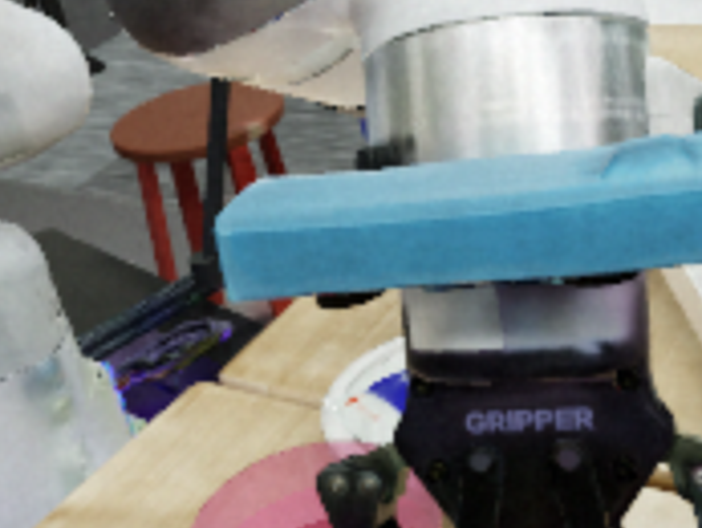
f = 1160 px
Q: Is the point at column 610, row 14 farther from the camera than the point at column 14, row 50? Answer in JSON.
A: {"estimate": false}
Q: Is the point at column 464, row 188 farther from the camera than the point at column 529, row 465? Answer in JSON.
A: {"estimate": false}
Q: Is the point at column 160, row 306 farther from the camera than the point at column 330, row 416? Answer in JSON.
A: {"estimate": true}
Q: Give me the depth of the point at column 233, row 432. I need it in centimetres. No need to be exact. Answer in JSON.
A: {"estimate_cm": 67}
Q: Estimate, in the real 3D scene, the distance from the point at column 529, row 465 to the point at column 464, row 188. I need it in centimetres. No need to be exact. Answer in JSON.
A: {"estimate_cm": 11}
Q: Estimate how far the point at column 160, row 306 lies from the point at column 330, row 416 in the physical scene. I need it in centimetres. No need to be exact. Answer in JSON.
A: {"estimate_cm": 64}
